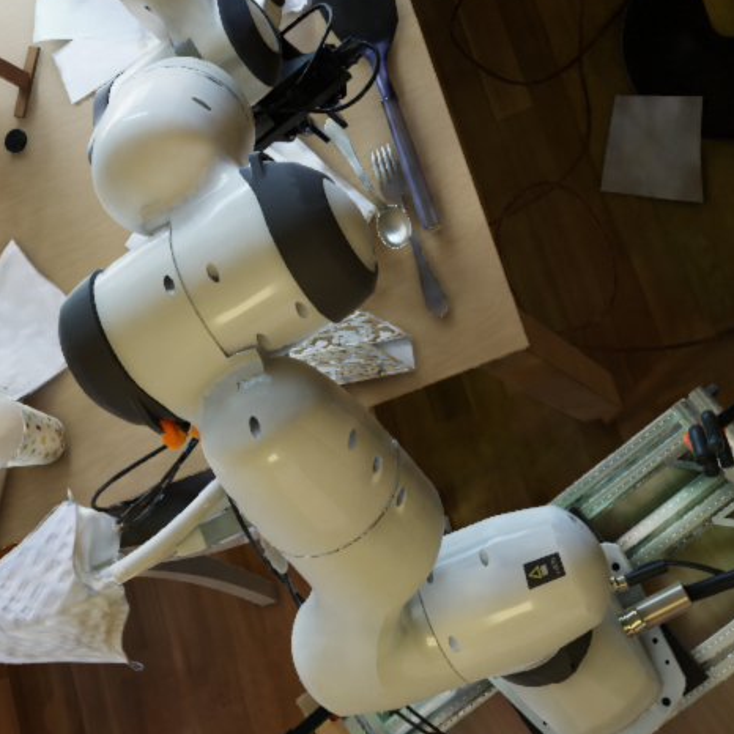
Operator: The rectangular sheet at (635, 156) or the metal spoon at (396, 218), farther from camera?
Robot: the rectangular sheet
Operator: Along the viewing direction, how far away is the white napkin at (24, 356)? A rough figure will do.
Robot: about 166 cm
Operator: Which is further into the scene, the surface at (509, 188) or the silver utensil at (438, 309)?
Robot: the surface at (509, 188)
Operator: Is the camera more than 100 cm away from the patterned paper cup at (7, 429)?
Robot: yep
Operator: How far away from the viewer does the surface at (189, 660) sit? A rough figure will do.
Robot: about 235 cm
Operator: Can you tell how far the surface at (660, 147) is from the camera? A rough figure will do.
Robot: about 216 cm
